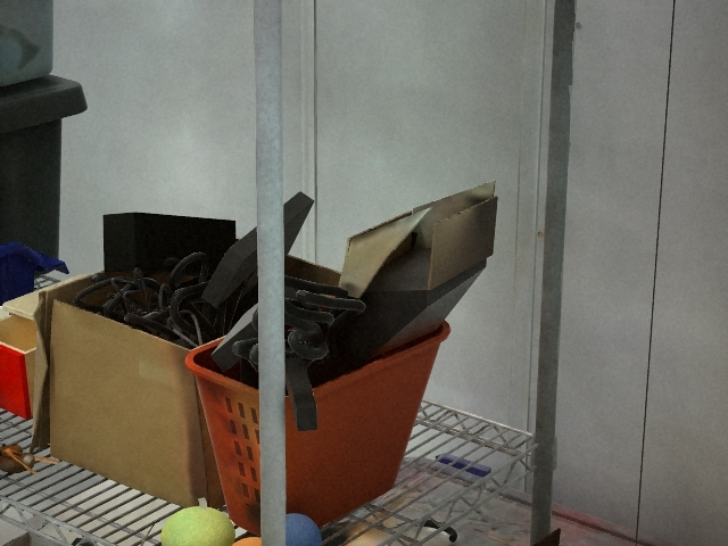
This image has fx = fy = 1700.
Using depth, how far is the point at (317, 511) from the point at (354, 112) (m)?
Roughly 1.18 meters
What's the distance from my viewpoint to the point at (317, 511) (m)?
Roughly 1.88 meters
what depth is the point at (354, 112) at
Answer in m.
Roughly 2.92 meters
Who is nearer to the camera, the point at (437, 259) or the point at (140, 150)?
The point at (437, 259)
